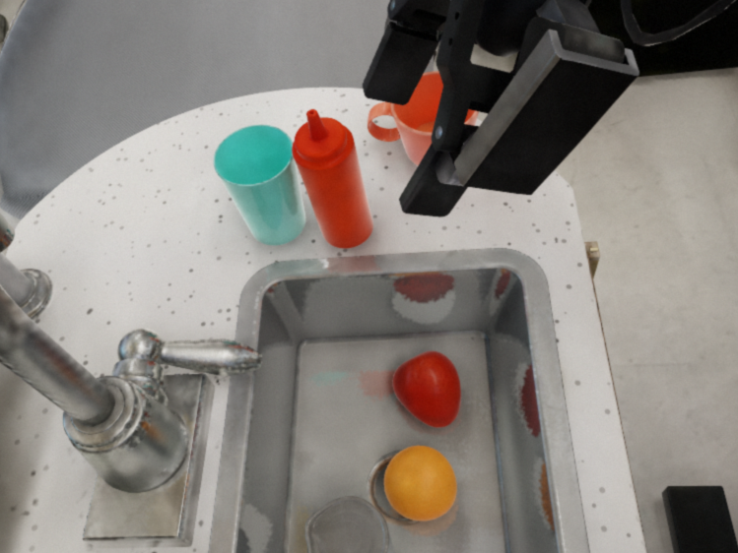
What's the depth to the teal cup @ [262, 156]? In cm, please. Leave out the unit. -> 43.5
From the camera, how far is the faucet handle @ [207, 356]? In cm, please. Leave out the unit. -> 36.7
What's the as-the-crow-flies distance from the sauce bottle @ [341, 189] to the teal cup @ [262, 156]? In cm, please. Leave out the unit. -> 7.6
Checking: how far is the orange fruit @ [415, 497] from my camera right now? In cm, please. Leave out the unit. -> 37.9
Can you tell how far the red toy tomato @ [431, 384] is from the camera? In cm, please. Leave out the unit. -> 41.6
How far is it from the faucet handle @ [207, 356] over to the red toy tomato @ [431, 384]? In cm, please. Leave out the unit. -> 13.5
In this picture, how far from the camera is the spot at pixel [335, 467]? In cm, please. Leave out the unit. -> 43.0
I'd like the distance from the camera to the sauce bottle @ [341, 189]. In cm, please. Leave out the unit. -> 38.6
